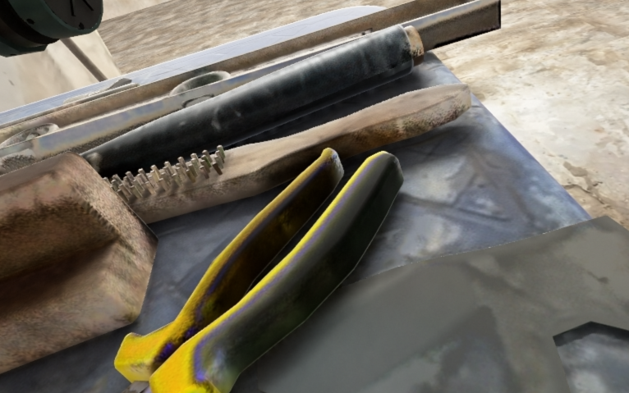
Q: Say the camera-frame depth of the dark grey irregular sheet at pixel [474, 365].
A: 0.121m
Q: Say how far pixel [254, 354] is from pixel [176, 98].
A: 0.218m
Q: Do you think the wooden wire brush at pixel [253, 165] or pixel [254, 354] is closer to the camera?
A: pixel [254, 354]
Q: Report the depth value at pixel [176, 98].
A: 0.304m
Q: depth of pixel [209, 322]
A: 0.152m
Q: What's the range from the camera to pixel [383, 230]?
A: 0.177m
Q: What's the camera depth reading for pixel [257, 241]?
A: 0.171m
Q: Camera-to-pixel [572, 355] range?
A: 0.117m
